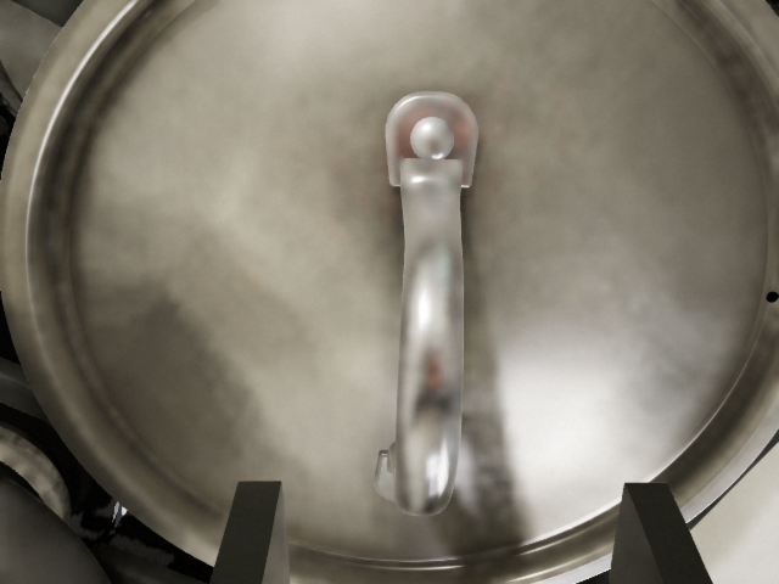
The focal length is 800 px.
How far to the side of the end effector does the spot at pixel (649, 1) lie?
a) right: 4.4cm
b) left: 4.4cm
a
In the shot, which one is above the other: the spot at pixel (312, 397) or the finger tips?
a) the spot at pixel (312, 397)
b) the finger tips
a
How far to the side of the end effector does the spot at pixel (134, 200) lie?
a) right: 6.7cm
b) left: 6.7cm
b
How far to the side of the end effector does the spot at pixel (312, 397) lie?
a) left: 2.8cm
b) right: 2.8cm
a
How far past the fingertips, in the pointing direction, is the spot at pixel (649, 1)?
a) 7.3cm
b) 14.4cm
a
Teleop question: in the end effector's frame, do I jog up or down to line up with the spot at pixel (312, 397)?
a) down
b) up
a
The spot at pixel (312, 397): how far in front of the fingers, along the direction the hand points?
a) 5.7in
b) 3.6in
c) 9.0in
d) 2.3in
d
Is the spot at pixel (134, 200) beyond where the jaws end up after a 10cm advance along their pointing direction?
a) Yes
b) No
b
